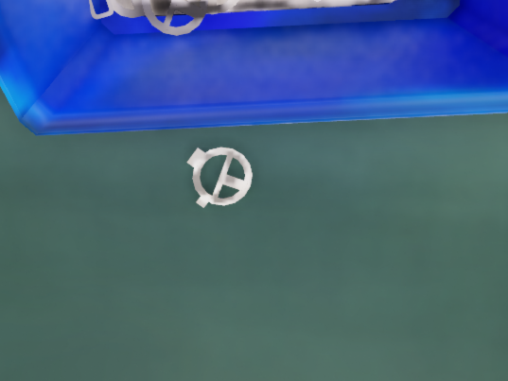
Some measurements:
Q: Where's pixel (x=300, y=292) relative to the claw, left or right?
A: It's right for pixel (x=300, y=292).
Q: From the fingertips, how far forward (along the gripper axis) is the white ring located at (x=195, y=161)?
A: Estimated 93mm.
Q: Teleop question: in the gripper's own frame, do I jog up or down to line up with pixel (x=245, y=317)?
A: You'd move down.
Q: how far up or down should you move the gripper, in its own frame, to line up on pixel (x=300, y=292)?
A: The gripper should go 50mm down.
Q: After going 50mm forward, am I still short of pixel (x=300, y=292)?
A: yes
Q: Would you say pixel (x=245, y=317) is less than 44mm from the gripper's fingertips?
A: no
